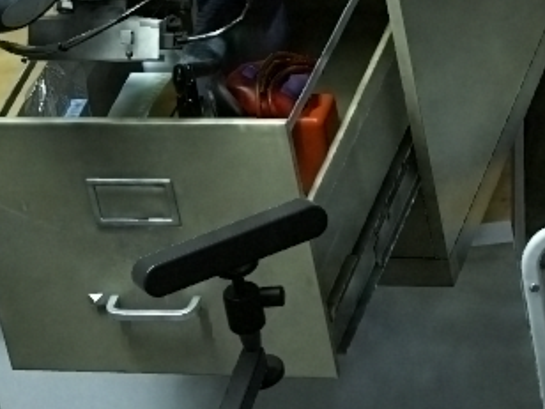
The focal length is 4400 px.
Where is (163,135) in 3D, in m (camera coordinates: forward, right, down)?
(4.240, -0.105, -0.066)

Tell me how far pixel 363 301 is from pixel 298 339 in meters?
0.138

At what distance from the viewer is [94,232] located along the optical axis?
4334 mm

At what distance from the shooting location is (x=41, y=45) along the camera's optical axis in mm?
4176

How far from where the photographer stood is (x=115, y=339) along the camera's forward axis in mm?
4406

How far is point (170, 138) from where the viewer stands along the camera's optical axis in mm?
4240

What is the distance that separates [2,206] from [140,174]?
0.159 metres

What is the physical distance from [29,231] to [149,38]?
30.9cm

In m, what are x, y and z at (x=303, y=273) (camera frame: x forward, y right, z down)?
(4.290, 0.030, 0.067)

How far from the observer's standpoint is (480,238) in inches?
187.97

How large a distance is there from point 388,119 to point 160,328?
13.90 inches

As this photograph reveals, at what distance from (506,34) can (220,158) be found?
70.1 cm

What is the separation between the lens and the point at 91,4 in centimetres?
417.7

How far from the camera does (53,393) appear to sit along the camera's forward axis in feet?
16.236

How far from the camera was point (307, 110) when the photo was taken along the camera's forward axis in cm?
457.0

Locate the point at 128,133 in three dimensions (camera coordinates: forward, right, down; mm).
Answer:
(4251, -139, -68)

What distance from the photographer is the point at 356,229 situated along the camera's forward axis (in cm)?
444.9
